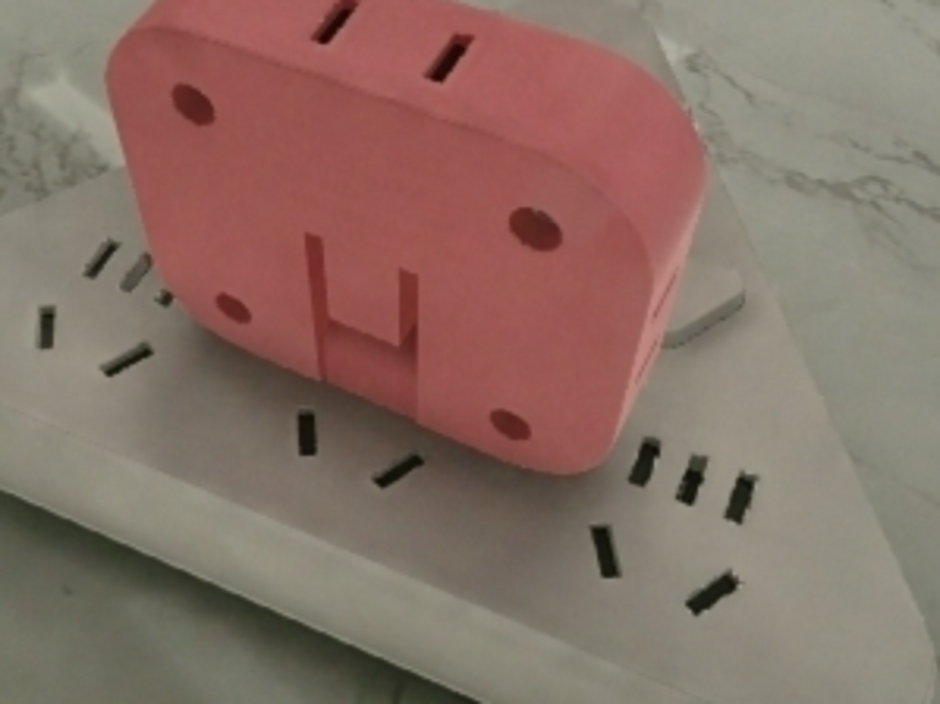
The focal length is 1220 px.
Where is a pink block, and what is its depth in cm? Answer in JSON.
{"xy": [488, 177], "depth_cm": 11.7}
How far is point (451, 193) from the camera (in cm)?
12.1
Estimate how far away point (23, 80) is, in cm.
27.6
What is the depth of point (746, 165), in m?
0.27
